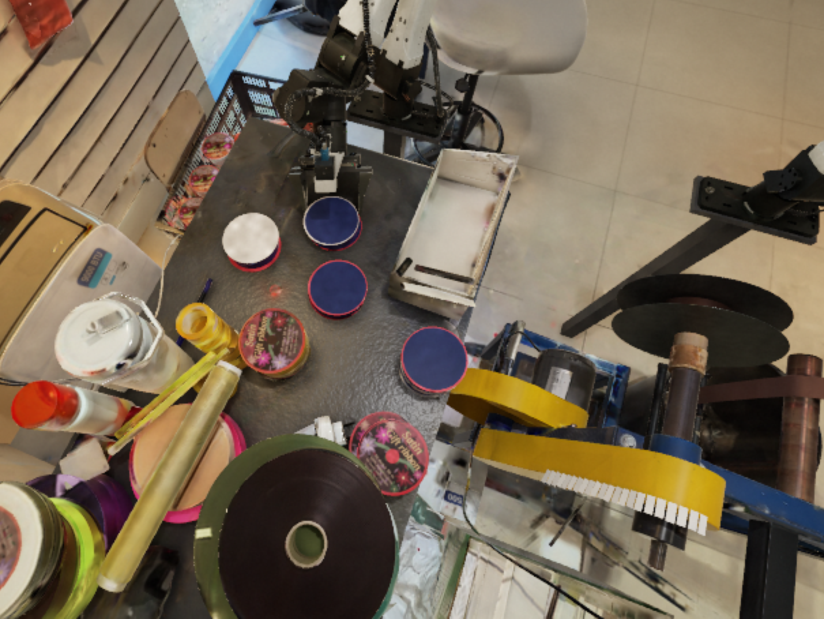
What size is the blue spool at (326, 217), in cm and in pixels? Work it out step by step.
Actual size ~ 10.2 cm
Edge pixels: (312, 203), (353, 243)
Apparent size = sqrt((353 - 312)**2 + (243 - 203)**2) = 57 px
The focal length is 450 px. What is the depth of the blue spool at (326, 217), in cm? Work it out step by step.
Depth = focal length * actual size / apparent size = 450 * 10.2 / 57 = 80.5 cm
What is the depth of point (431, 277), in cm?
76.1
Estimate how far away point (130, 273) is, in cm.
105.8
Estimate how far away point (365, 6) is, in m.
0.630
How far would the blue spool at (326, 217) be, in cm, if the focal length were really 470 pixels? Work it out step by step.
Depth = focal length * actual size / apparent size = 470 * 10.2 / 57 = 84.1 cm
